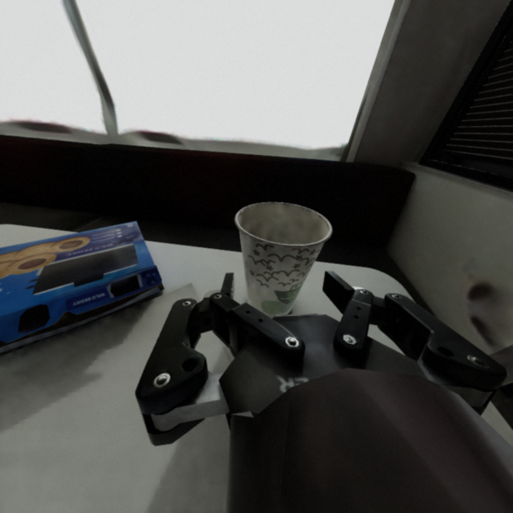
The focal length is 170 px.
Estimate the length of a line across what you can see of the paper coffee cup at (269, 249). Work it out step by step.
True size ~ 11.4 cm
Edge pixels: (246, 293), (294, 204)
Apparent size = sqrt((294 - 246)**2 + (293 - 204)**2) = 101 px
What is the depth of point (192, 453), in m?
0.115
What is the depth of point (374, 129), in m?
0.750
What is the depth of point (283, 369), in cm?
6.7
